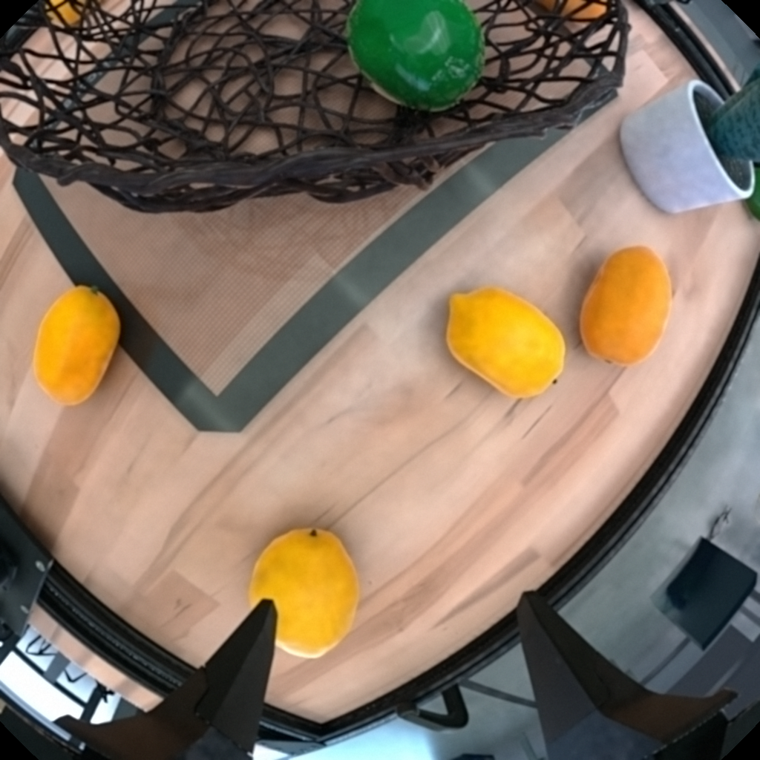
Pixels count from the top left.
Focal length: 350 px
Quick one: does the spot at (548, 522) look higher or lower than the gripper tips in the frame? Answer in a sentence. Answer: The spot at (548, 522) is higher in the frame.
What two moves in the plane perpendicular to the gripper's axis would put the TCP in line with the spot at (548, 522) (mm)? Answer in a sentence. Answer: The alignment correction needed for the spot at (548, 522) in the tool frame is 121 millimetres right and 70 millimetres down.
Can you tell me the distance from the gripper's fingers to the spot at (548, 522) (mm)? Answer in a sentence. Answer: The fingertips are 182 millimetres from the spot at (548, 522).
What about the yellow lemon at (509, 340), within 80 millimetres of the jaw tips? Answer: No
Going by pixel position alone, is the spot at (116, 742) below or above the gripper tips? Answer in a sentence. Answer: The spot at (116, 742) appears below the gripper tips in the camera image.
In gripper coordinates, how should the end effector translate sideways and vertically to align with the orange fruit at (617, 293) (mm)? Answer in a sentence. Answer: To center the orange fruit at (617, 293) on the tool axis, the gripper moves 127 millimetres right and 98 millimetres up.
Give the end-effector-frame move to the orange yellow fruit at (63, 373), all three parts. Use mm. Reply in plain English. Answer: 164 millimetres left, 66 millimetres up and 51 millimetres forward, relative to the hand.
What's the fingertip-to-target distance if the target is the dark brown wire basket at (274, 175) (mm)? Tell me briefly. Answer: About 130 millimetres from the dark brown wire basket at (274, 175).
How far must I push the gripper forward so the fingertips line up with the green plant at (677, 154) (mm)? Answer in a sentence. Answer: I'd say 113 millimetres.
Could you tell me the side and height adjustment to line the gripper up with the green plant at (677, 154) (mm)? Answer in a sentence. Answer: I'd say 195 millimetres right and 204 millimetres up.
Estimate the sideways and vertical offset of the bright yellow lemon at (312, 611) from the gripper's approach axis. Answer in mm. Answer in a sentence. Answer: To line the gripper up with the bright yellow lemon at (312, 611) in its own frame, it should move 40 millimetres left and 56 millimetres down.
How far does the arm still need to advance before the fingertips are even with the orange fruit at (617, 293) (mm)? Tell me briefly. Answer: About 99 millimetres along the axis.
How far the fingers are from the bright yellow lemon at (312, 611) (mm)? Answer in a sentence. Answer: The bright yellow lemon at (312, 611) is 79 millimetres away.
